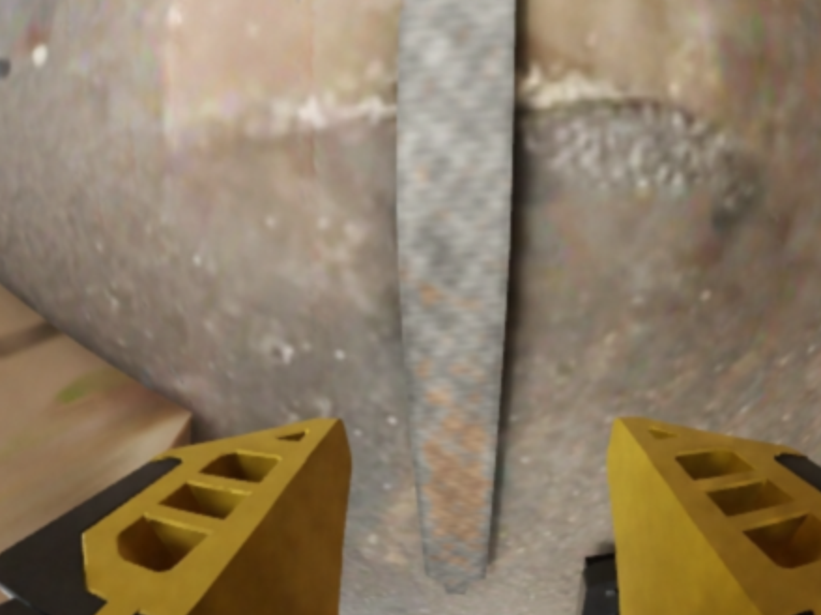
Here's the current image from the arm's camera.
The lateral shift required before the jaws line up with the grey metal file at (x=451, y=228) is 0.6 cm to the left.
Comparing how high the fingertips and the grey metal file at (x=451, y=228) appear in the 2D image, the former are lower.
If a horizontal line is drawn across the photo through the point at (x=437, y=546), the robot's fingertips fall above it.
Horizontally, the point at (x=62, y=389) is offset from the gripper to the left.
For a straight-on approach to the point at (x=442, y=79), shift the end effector 0.8 cm to the left and 6.6 cm up.
